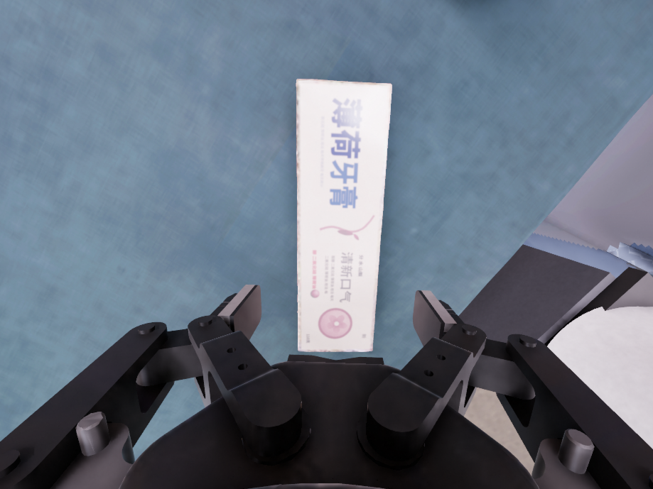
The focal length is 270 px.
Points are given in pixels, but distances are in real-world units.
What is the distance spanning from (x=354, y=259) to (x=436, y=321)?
0.290 ft

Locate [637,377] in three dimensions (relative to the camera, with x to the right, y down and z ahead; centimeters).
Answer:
(23.7, 10.2, 19.1)

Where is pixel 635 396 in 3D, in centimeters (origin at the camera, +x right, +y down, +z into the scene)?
(23.1, 11.3, 18.6)

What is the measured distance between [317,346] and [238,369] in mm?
147

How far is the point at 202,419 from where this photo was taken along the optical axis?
2.49 inches

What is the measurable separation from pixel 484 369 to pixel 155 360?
0.118 m

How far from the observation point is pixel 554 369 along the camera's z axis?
0.078m

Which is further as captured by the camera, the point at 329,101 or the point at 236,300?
the point at 329,101

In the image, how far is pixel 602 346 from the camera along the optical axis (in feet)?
0.710

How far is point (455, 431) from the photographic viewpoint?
0.195ft

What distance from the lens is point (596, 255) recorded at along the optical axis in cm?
39.1

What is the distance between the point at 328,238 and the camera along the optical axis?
0.619 ft

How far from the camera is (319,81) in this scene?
165mm

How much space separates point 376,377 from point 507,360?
0.167 ft

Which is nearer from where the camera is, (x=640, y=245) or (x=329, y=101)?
(x=329, y=101)

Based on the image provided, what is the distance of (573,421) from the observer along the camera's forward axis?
6.1 centimetres

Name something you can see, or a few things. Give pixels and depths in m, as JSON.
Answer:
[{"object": "white toothpaste box", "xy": [329, 311], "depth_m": 0.202}]

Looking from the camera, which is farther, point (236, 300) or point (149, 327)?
point (236, 300)
